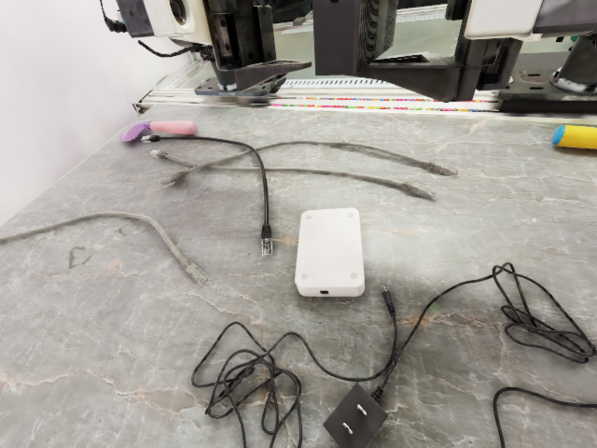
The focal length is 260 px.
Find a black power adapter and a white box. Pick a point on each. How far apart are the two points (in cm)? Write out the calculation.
Black power adapter: at (350, 416), depth ≈ 16.7 cm
White box: at (337, 244), depth ≈ 28.2 cm
Gap across the image ≈ 10.2 cm
Depth gap = 28.2 - 16.7 = 11.5 cm
Straight-line distance = √(gap across the image² + depth gap²) = √(10.2² + 11.5²) = 15.4 cm
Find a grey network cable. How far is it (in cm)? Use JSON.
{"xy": [452, 168], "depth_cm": 33.8}
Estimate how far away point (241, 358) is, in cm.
24.8
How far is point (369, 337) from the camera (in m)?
0.239
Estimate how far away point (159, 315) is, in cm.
29.4
